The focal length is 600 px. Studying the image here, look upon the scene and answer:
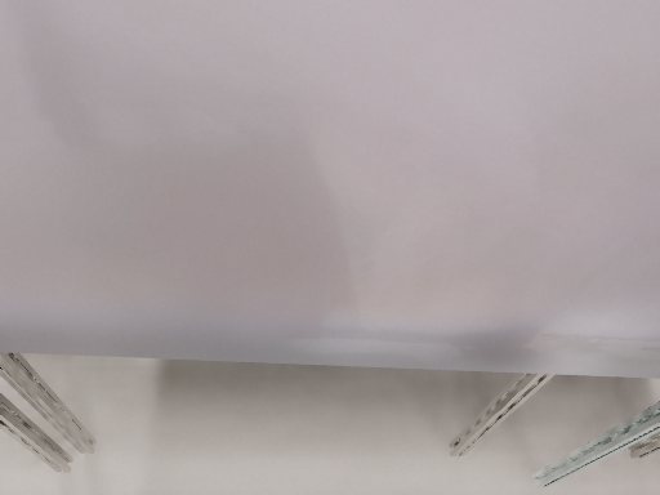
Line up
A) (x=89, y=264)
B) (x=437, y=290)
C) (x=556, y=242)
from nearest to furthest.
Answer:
(x=556, y=242) < (x=89, y=264) < (x=437, y=290)

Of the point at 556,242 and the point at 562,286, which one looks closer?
the point at 556,242

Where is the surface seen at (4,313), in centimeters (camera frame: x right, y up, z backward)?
(-38.1, -7.8, -70.1)

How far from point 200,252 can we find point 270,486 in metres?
0.914

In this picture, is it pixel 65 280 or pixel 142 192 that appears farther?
pixel 65 280

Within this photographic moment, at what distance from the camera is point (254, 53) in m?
0.383

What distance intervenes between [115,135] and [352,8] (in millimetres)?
206

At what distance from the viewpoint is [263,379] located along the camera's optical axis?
146.1cm

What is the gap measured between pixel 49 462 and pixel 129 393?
0.750ft

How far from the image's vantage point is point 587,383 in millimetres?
1535

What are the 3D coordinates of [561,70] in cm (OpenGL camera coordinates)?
(15.2, 11.6, -39.2)

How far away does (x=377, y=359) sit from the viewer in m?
0.810

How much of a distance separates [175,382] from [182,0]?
1.216 meters

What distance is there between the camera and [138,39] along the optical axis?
1.228ft

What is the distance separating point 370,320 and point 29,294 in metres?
0.385

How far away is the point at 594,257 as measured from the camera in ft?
1.925

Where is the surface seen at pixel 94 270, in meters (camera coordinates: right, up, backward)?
(-0.241, -0.023, -0.614)

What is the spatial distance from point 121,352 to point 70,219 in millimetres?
308

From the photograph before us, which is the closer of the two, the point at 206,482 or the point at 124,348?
the point at 124,348

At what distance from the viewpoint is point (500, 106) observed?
420 mm

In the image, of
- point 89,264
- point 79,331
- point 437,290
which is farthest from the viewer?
point 79,331

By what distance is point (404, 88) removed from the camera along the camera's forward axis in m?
0.406

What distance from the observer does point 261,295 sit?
2.163 feet
